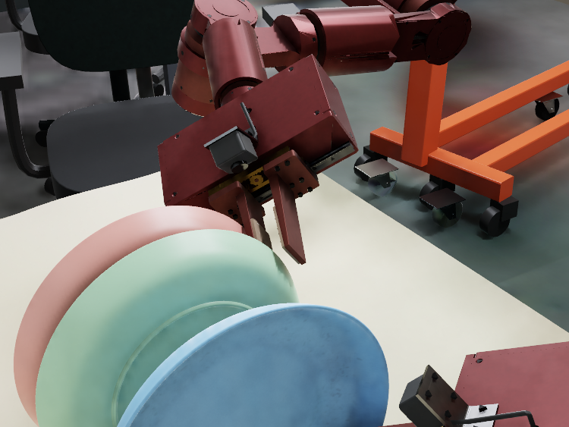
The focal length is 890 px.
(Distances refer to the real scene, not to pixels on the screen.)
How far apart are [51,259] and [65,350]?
40.9cm

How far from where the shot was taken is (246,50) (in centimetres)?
72.4

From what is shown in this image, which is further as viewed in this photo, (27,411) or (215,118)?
(215,118)

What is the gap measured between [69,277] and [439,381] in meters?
0.230

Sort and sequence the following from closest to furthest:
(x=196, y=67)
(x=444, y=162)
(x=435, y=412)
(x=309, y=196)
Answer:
(x=435, y=412)
(x=196, y=67)
(x=309, y=196)
(x=444, y=162)

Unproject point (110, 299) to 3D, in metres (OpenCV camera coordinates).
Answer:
(-0.101, 0.050, 0.517)

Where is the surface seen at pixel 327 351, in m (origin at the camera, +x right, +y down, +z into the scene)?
(0.026, 0.085, 0.545)

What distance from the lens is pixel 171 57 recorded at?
2.028m

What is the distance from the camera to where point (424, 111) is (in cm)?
243.9

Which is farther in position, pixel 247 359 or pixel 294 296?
pixel 294 296

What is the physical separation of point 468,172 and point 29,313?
1992 millimetres

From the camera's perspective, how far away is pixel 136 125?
1.950 m

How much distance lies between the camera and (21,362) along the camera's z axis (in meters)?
0.557

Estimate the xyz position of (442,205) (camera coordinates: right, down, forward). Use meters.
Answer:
(0.424, -0.020, 2.386)

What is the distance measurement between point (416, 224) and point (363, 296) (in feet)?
5.530

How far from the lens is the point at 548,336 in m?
0.774

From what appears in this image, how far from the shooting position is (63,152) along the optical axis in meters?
1.841

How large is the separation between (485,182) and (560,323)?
0.476 meters

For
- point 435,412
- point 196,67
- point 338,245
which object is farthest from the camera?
point 338,245

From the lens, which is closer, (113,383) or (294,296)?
(113,383)

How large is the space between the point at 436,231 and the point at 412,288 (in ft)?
5.373

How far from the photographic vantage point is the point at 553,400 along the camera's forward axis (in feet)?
1.580

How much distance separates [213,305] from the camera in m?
0.546
